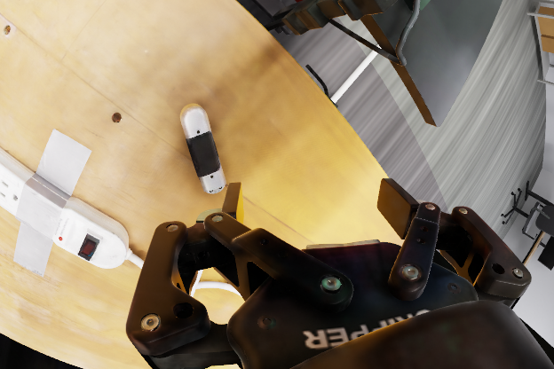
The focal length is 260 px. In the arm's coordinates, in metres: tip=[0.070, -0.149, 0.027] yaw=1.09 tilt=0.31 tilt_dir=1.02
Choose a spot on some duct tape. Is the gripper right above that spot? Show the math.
Duct tape: pixel (43, 208)
Where the gripper would land: (256, 139)
Offset right in the picture ≈ -0.225 m
Offset up in the picture ≈ -0.019 m
Picture right, in the arm's axes = (cos(yaw), sin(yaw)) = (cos(1.09), sin(1.09)) = (0.462, 0.887)
Picture up, in the arm's axes = (-sin(yaw), cos(yaw)) = (-0.887, 0.462)
Move = offset right · picture right + offset up · picture up = -0.225 · (0.462, 0.887) + (-0.019) · (-0.887, 0.462) = (-0.087, -0.208) m
New position = tip + move = (0.070, -0.149) + (-0.087, -0.208) = (-0.017, -0.357) m
Distance to move = √((-0.087)² + (-0.208)²) = 0.225 m
Lined up (within 0.02 m)? 0.225 ≥ 0.02, so no
